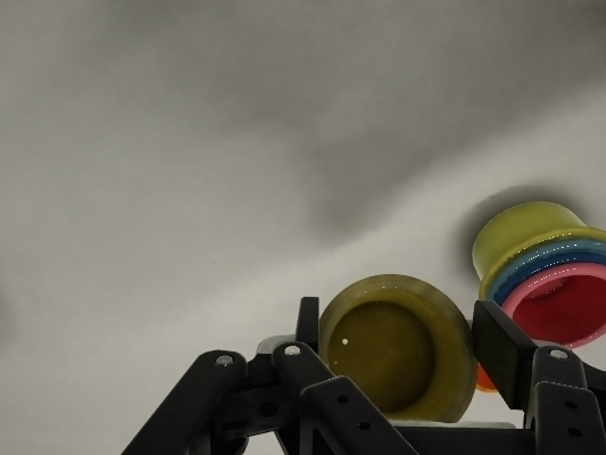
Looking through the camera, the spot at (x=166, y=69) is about 0.223 metres away.
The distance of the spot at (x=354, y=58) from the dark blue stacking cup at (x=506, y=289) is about 0.150 metres.
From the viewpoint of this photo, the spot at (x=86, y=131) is 0.245 metres away.
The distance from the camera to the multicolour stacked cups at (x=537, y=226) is 0.238 metres.
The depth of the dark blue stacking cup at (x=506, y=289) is 0.227 metres.
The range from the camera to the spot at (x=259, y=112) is 0.235 metres.
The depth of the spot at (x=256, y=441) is 0.431 metres.
